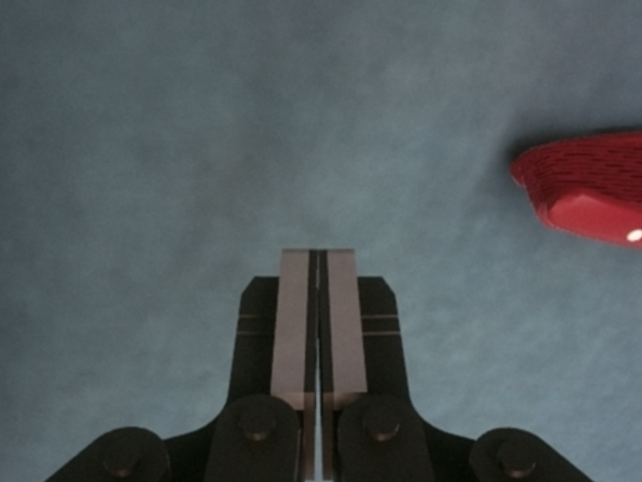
* **measured depth of the spot at 641,383:** 10.2 inches
* **measured depth of the spot at 470,4:** 6.6 inches
* **measured depth of the spot at 372,58:** 6.7 inches
* **measured depth of the spot at 257,14:** 6.3 inches
* **measured depth of the spot at 61,54:** 6.2 inches
* **measured depth of the spot at 323,18:** 6.4 inches
* **the spot at 267,475 range from camera:** 4.2 inches
* **3D dist the spot at 257,14 to the spot at 323,18:** 0.5 inches
